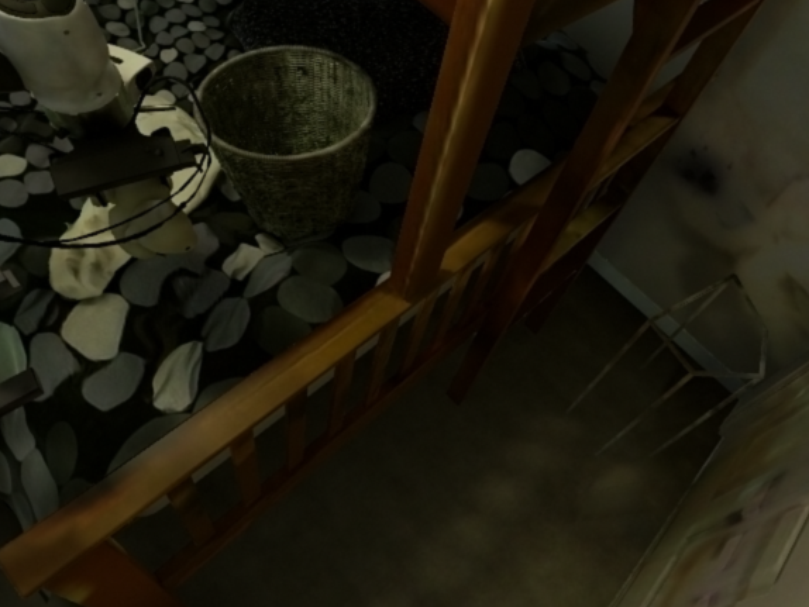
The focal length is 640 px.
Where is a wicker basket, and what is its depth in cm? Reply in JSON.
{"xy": [313, 190], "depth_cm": 104.3}
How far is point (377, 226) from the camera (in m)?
1.23
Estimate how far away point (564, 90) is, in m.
1.60
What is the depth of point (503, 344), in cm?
208.8
